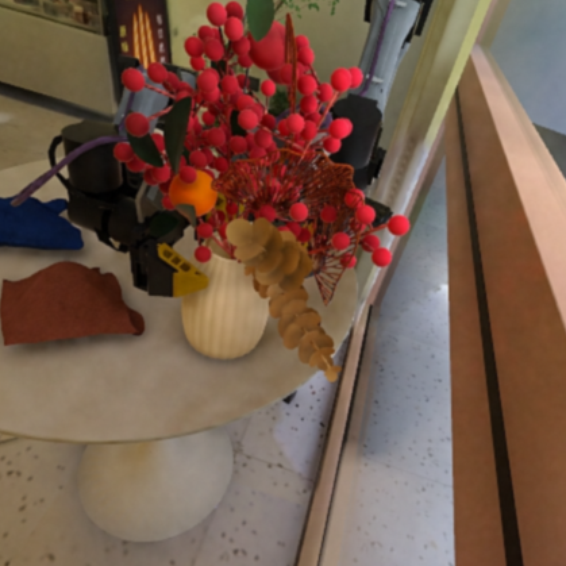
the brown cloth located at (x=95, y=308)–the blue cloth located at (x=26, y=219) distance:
216 mm
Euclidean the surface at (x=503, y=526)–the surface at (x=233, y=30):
342 mm
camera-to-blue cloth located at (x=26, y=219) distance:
649 mm
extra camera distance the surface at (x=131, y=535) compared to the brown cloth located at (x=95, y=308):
469 mm
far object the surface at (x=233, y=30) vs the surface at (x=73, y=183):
The surface at (x=73, y=183)
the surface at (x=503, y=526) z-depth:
225 mm
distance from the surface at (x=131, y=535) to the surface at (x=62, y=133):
947 mm
